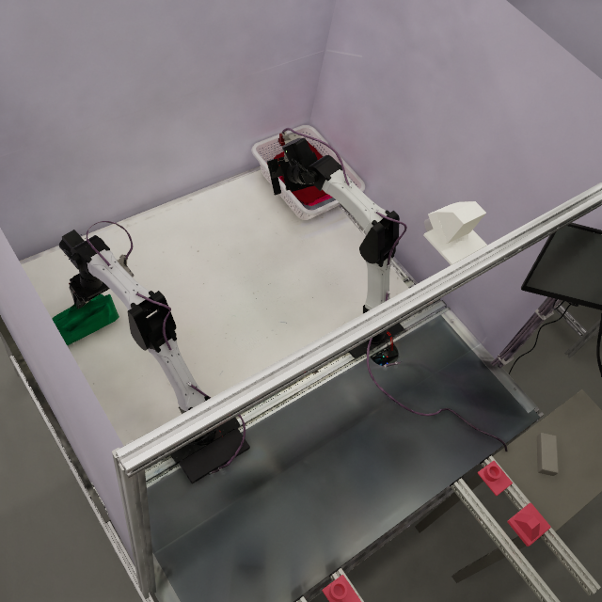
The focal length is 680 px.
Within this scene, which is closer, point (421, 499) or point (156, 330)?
point (156, 330)

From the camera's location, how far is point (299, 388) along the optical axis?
197.5 centimetres

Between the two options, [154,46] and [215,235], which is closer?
[154,46]

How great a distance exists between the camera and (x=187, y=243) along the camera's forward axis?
2192 mm

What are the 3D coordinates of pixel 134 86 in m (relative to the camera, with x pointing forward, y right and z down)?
(1.824, -0.447, -0.578)

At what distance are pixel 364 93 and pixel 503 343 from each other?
34.82 inches

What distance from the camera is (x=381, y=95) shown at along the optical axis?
2.05 metres

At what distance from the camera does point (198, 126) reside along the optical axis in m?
2.10

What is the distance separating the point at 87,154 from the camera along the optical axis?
1913mm

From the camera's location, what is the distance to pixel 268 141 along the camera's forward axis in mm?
2343

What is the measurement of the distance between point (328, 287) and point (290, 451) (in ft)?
1.88

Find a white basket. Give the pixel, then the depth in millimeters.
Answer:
(302, 210), 2195 millimeters

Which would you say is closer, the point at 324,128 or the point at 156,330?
the point at 156,330

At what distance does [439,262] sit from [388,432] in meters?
0.58

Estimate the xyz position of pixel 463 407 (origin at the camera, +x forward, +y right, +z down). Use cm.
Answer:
(202.1, 48.4, 31.8)

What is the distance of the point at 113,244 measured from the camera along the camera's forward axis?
2.14 m

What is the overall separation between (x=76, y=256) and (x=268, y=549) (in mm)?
871

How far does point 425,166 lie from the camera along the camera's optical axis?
2.02m
